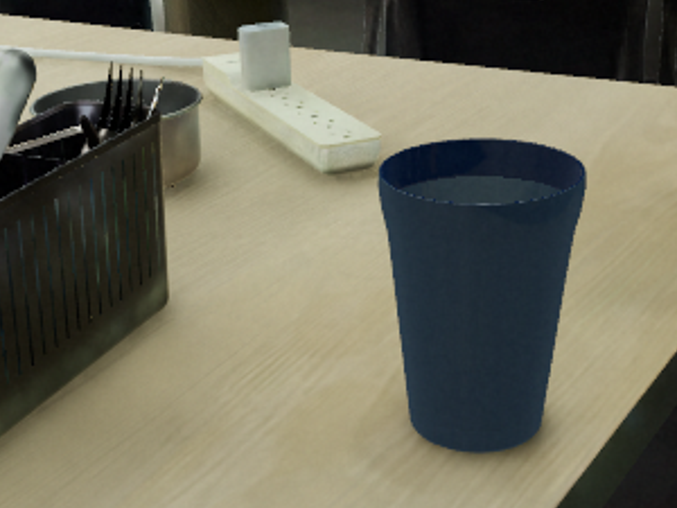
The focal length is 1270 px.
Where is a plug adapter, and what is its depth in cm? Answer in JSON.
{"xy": [260, 55], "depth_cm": 99.9}
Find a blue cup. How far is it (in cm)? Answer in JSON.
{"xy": [461, 265], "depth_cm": 50.6}
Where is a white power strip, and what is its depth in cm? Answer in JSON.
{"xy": [357, 143], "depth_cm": 88.6}
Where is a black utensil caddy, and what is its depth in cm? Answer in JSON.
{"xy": [25, 330], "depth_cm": 58.8}
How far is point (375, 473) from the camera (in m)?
0.548
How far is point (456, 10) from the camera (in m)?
1.856
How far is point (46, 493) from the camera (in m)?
0.546
